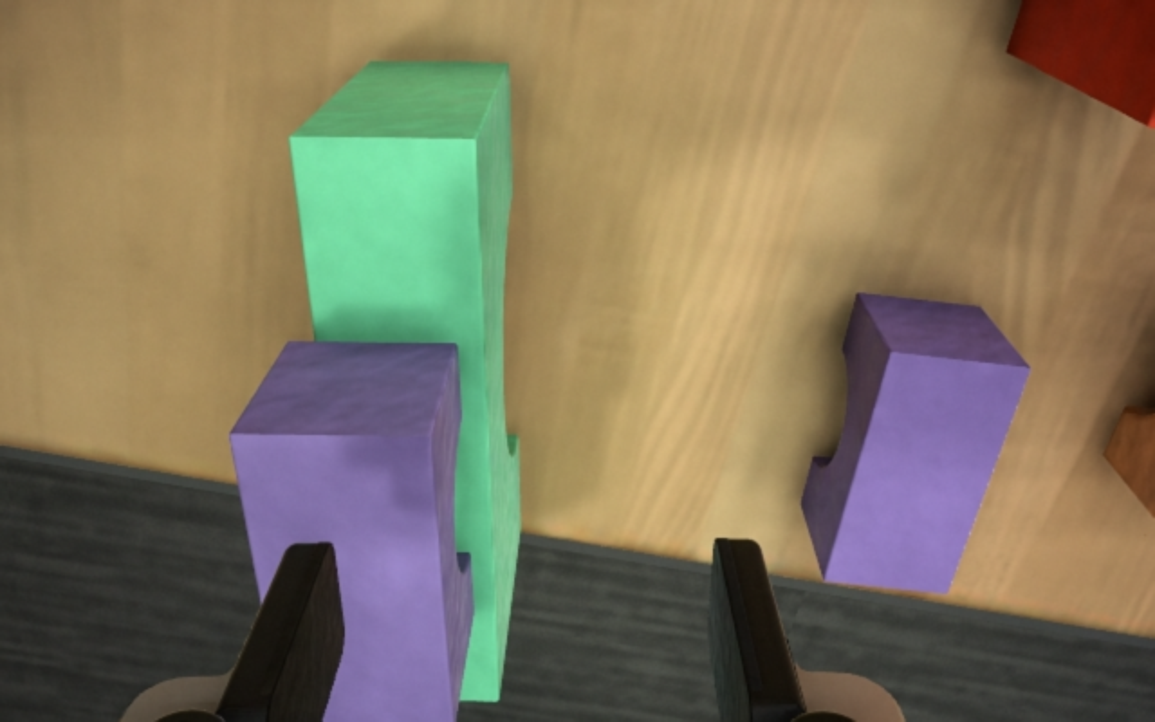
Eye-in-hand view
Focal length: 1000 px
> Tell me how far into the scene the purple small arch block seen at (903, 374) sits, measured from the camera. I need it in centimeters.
About 25.4 centimeters.
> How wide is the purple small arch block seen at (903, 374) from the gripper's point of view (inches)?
I'd say 1.6 inches.
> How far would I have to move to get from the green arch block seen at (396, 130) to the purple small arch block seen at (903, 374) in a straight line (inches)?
Best guess: 5.5 inches.
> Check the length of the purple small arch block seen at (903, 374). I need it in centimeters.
My estimate is 8.3 centimeters.
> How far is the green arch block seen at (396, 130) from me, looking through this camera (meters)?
I'd say 0.196 meters.
